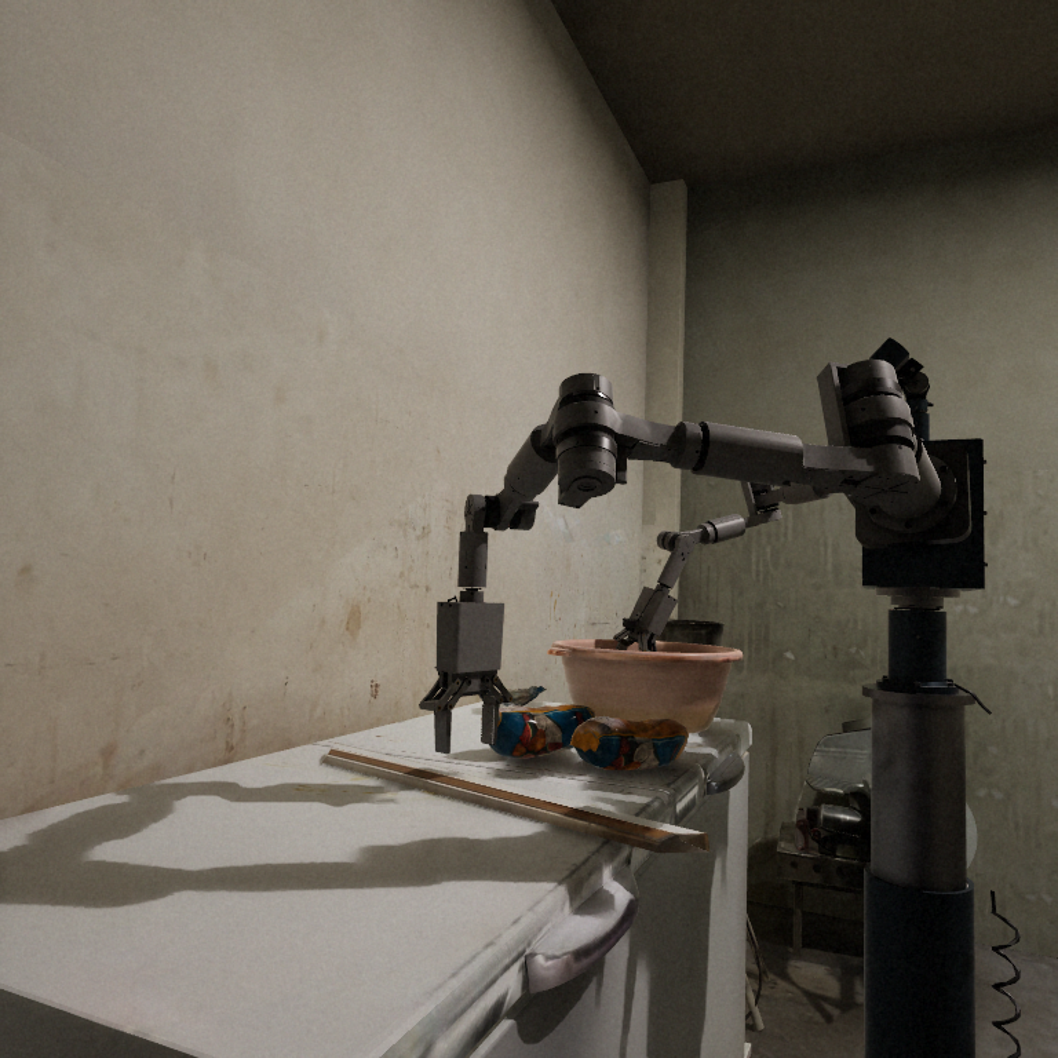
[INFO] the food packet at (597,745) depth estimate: 1.26 metres
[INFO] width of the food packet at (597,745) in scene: 0.08 metres
